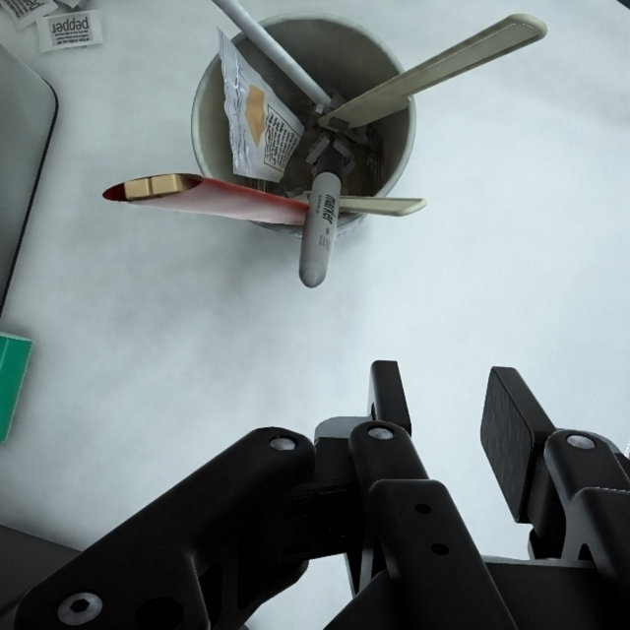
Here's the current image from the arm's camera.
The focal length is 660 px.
> Compute the norm of the vector from the point at [257, 523] to the straw located at [314, 93]. Answer in m. Roughly is fine.
0.22
> quick check: the straw located at [314, 93] or the cream knife located at [444, 64] closer to cam?
cream knife
> Seen from the camera, which is farther off, the grey pen located at [322, 241] or the white packet located at [274, 128]?
white packet
> What depth does the camera see the pepper packet located at [74, 30] at? Answer in m. Roughly is fine.
0.39
> depth of the point at [257, 523]
Answer in m. Roughly is fine.
0.12
> Is the point at [242, 604] more in the foreground than the point at [154, 243]?
yes
> does the point at [359, 31] exceed 0.5m in distance from the camera
no
> Depth reading at the point at [254, 606]? Answer in m. Roughly is fine.
0.11
